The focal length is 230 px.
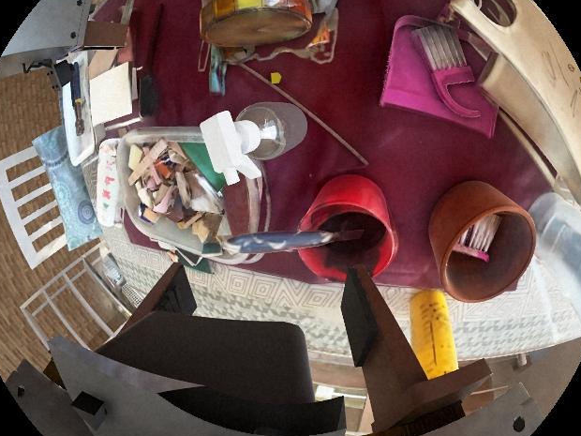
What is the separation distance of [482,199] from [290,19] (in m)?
0.25

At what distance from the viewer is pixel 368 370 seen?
6.6 centimetres

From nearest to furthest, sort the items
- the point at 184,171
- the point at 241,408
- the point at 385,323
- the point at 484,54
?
the point at 241,408 < the point at 385,323 < the point at 484,54 < the point at 184,171

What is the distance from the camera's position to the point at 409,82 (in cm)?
19.2

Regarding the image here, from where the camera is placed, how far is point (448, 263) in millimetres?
243

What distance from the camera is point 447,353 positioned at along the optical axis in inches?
7.75

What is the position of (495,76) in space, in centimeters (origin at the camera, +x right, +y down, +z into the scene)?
(20.8, -14.2, 12.8)

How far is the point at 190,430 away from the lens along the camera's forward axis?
0.01m

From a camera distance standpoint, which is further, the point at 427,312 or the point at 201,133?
the point at 427,312

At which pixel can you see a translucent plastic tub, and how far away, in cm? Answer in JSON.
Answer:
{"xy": [191, 240], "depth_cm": 34.9}

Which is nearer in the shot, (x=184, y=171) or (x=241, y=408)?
(x=241, y=408)

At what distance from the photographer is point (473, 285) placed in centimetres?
20.8

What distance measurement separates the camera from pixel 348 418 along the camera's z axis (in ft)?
1.35

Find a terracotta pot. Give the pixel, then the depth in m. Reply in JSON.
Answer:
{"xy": [455, 212], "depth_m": 0.190}

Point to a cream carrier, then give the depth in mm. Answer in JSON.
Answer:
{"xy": [513, 96], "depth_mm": 125}

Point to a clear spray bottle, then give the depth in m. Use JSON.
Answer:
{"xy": [279, 138], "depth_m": 0.187}

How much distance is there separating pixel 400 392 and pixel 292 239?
15.6 cm

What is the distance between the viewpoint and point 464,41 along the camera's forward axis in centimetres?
14.2

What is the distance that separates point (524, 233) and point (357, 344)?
9.85 inches

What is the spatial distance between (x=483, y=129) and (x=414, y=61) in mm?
112

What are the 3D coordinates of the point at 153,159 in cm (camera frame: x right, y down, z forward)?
(-21.3, -9.0, 29.8)
